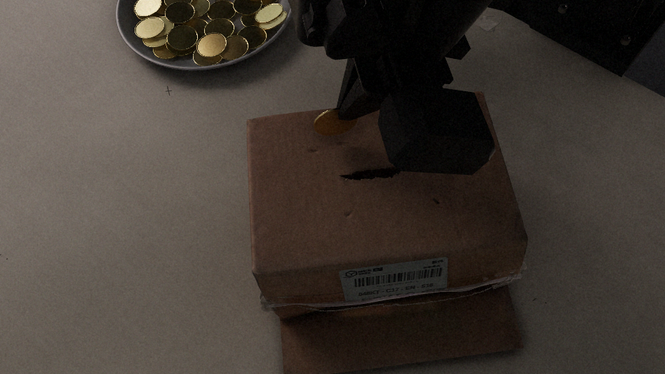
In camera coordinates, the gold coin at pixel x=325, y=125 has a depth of 437 mm.
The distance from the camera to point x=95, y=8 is 690 mm.
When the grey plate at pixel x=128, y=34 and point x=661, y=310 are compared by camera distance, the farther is the grey plate at pixel x=128, y=34.
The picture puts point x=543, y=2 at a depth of 637 mm.
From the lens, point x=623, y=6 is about 574 mm away.
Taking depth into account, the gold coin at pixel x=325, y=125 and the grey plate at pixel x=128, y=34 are 327 mm apart.
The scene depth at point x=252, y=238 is 419 mm.
